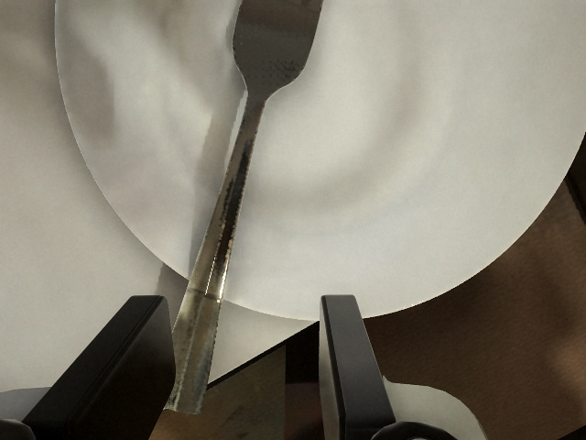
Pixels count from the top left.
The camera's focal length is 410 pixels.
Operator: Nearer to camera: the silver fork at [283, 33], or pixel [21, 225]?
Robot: The silver fork at [283, 33]
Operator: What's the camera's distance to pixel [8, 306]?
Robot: Roughly 0.168 m
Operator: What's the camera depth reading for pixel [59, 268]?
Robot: Roughly 0.164 m
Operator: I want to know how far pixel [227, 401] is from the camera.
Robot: Roughly 1.063 m
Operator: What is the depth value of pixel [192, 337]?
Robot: Roughly 0.149 m
